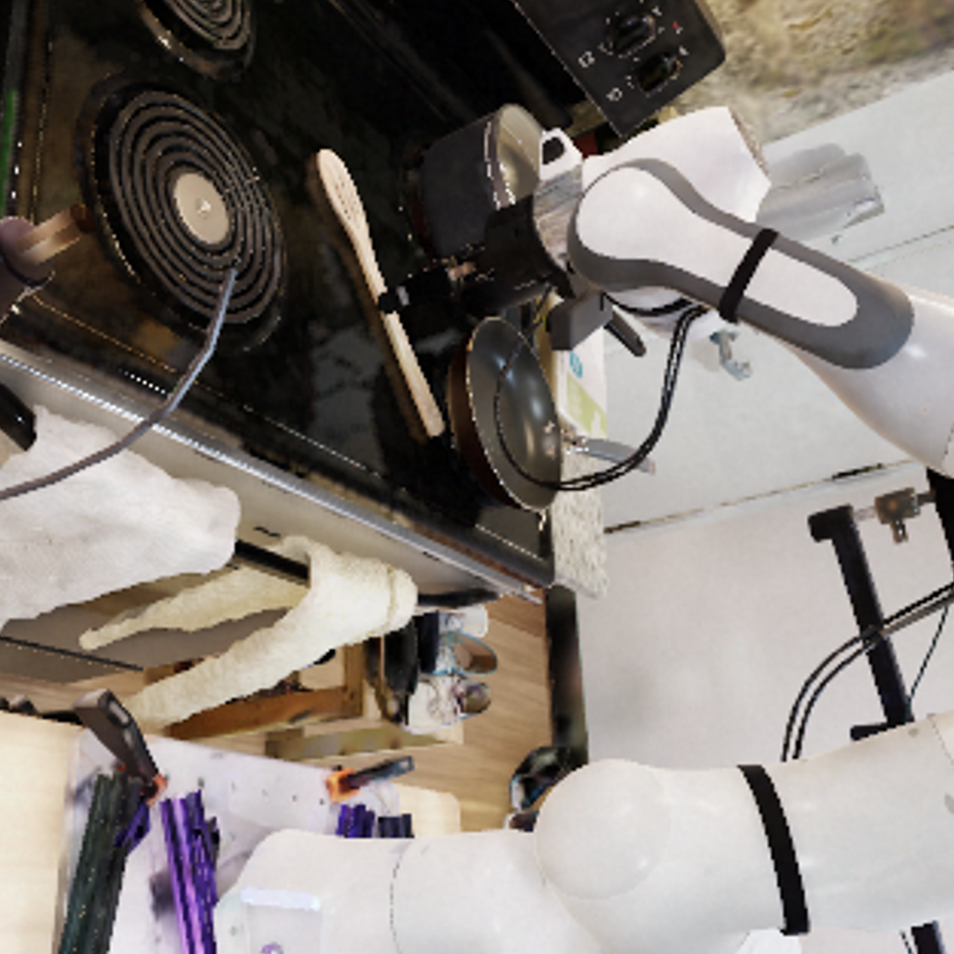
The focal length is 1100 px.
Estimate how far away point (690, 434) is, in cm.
253.7
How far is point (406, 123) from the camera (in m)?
1.239
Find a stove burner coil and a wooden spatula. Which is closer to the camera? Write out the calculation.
Stove burner coil: at (202, 205), depth ≈ 88.4 cm
Wooden spatula: at (348, 214), depth ≈ 106.5 cm
Depths: 88.4 < 106.5
Answer: stove burner coil
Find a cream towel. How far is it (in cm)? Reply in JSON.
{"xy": [373, 589], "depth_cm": 107.4}
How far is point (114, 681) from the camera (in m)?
1.902
